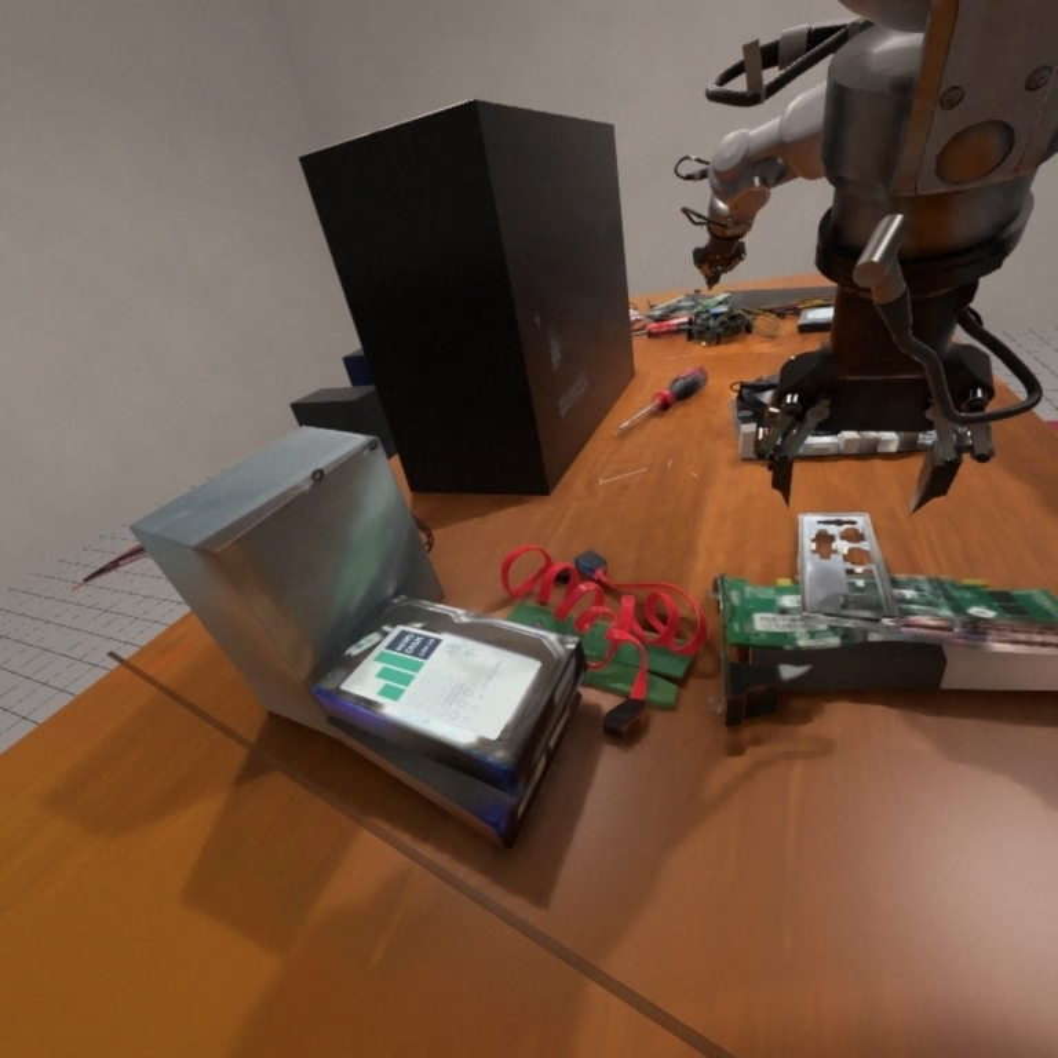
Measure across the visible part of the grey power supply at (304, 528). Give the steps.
Actual span ≈ 16.4 cm
Opposite edges: (219, 645), (373, 436)
Span in the image = √((373 − 219)² + (645 − 436)²) = 260 px
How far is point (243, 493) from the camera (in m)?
0.31
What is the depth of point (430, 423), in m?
0.56
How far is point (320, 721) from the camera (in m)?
0.33
